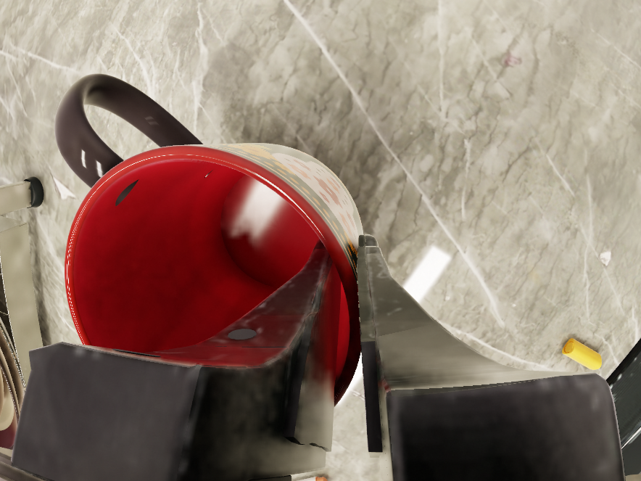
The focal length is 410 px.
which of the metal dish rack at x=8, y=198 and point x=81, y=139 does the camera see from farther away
metal dish rack at x=8, y=198

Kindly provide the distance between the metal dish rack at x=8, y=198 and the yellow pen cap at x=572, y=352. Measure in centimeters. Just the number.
41.0

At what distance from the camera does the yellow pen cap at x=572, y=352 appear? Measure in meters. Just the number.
0.228

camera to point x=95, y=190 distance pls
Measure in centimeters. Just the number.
11.7

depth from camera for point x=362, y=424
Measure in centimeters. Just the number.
28.0

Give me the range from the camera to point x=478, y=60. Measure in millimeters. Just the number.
206

